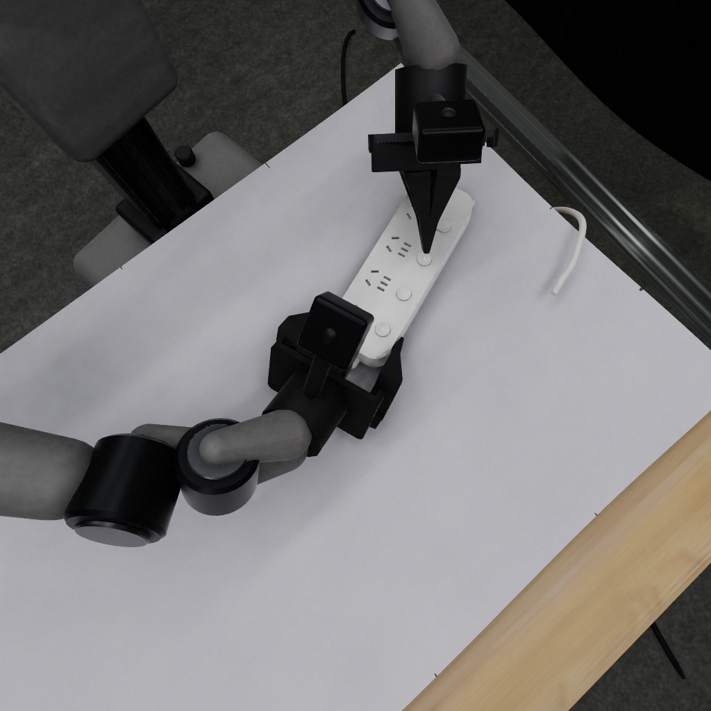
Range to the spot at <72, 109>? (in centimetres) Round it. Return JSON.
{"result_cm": 47}

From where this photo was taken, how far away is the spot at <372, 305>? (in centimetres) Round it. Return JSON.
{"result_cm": 43}

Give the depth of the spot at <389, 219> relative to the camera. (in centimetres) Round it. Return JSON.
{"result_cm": 49}

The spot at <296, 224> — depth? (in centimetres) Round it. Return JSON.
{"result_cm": 49}

